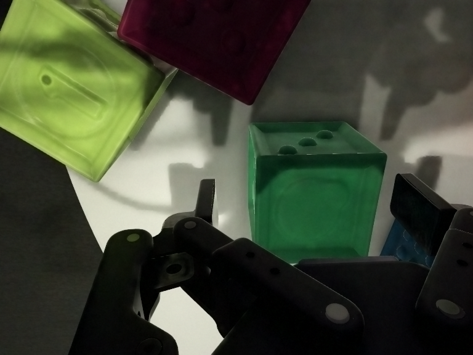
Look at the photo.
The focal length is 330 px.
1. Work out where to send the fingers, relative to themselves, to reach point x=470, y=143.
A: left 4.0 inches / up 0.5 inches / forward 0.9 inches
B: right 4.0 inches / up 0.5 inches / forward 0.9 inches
B: right 4.0 inches / up 0.5 inches / forward 0.9 inches
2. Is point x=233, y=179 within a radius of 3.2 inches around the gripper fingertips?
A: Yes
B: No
A: Yes
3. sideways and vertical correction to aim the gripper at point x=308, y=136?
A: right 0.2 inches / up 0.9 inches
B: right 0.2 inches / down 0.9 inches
A: right 0.2 inches / up 0.9 inches
